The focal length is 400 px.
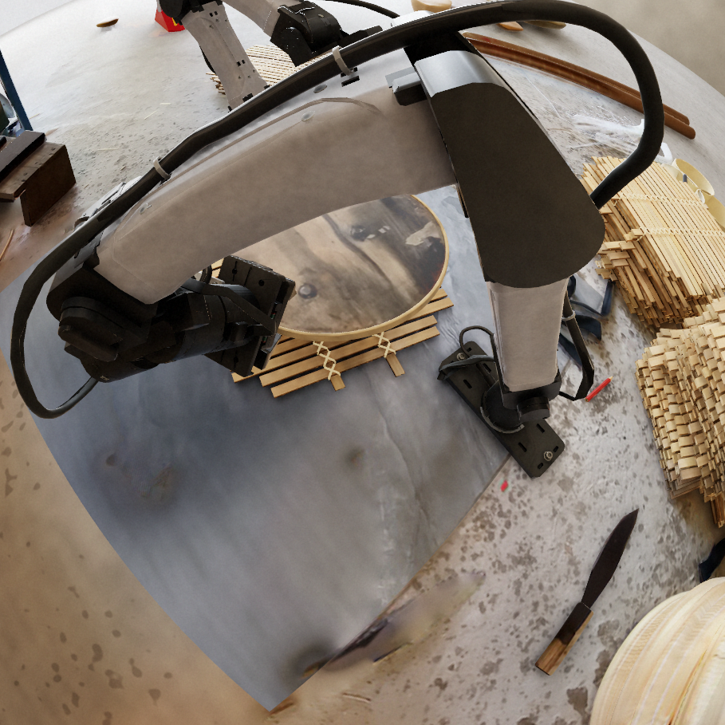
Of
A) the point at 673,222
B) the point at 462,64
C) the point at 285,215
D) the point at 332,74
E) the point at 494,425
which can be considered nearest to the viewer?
the point at 462,64

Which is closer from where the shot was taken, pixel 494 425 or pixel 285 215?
pixel 285 215

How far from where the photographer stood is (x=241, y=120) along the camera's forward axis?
14.5cm

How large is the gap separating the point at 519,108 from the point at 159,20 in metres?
2.012

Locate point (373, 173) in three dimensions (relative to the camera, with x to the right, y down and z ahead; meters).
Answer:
(0.005, -0.076, 0.151)

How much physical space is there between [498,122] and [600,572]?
0.546 meters

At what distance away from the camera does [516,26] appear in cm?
130.6

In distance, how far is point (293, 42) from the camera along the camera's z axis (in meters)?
0.405

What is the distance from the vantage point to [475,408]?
0.503 m

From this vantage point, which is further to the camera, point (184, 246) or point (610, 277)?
point (610, 277)

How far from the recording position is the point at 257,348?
1.170ft

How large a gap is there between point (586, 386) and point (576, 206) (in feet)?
0.802

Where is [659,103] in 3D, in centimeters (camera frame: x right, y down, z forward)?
(12.1, -10.3, 10.8)

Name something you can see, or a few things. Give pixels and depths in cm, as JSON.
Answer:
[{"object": "low wooden stool", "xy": [35, 186], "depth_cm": 54.0}, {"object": "tan bamboo slat mat", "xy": [336, 381], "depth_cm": 51.2}, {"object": "knife", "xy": [576, 622], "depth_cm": 38.5}, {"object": "brown poles", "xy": [488, 47], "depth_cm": 107.5}]

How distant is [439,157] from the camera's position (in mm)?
140

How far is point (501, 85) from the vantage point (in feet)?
0.325

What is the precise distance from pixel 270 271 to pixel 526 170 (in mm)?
257

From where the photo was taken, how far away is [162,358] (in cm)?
26.0
